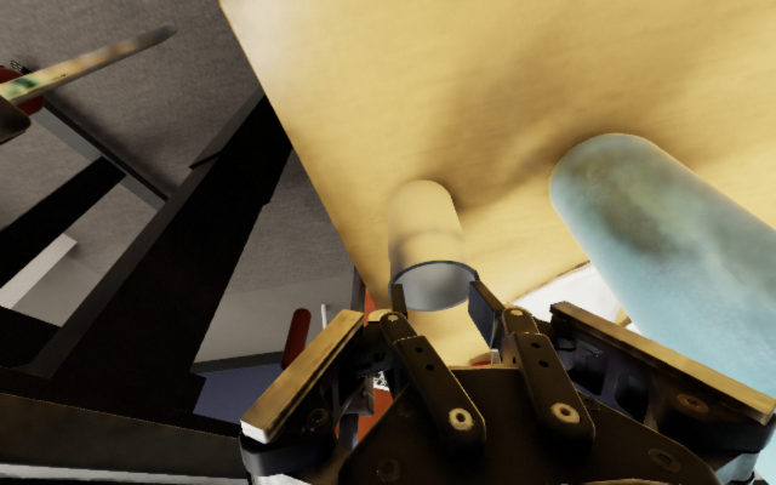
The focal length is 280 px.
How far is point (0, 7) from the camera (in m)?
0.685
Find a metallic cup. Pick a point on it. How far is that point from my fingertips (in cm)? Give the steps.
Where the fingertips would meet: at (435, 297), depth ≈ 16.9 cm
Metallic cup: at (444, 264), depth ≈ 21.2 cm
Ahead = object depth - fingertip depth = 21.2 - 16.9 = 4.3 cm
Right of the fingertips ≈ 1.4 cm
Down from the fingertips ≈ -1.6 cm
Distance = √(ahead² + right² + down²) = √(4.3² + 1.4² + (-1.6)²) = 4.8 cm
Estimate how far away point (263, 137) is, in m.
0.388
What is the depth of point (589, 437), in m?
0.062
